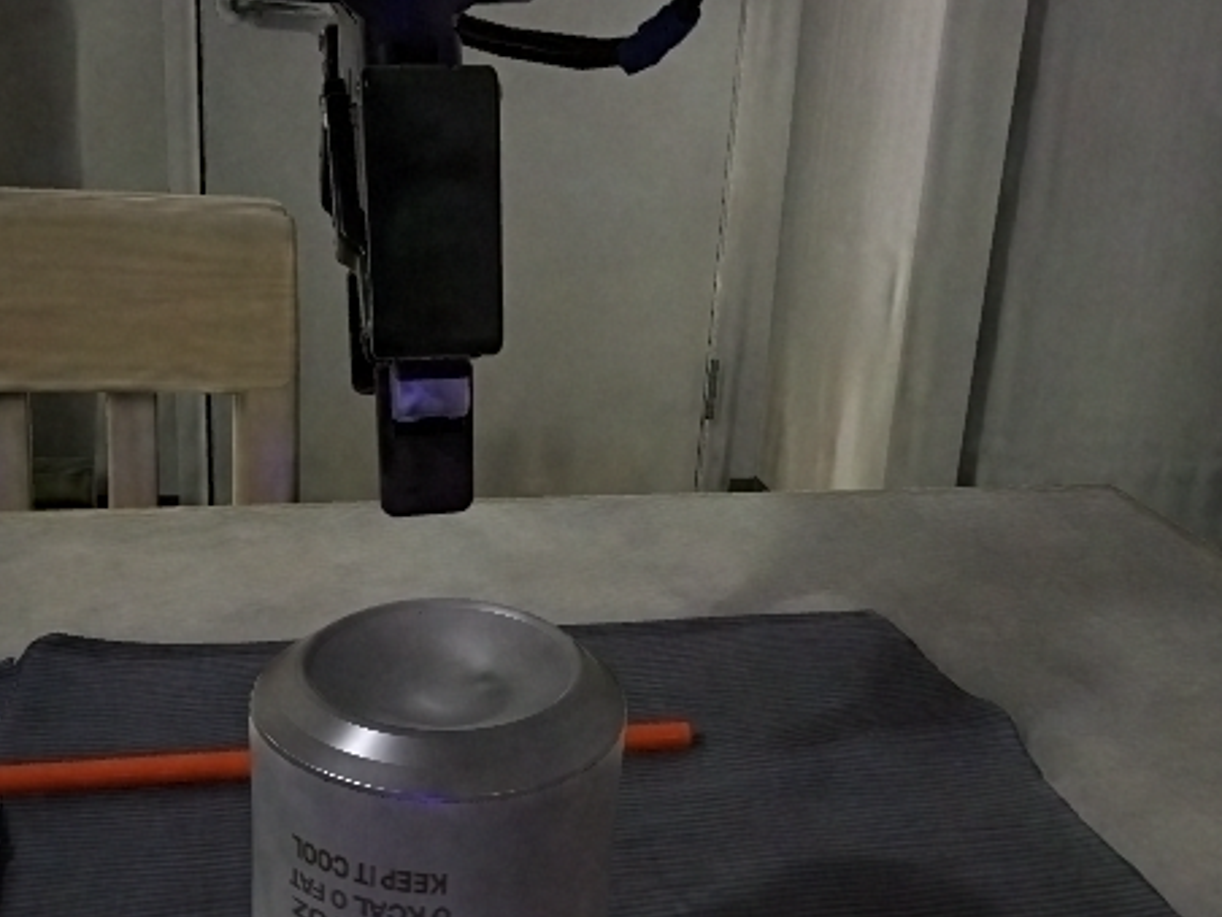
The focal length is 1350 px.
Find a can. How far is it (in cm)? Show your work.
Pixel: (433, 710)
Edge pixels: (252, 820), (616, 820)
Size in the image = 616 − 252 = 364 px
Actual size ≈ 6.3 cm
Distance = focal length × actual size / size in the image = 1350 × 6.3 / 364 = 23.4 cm
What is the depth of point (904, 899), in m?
0.380
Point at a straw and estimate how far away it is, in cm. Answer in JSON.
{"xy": [201, 764], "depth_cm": 41.0}
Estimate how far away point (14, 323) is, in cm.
66.6
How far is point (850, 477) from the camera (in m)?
2.213
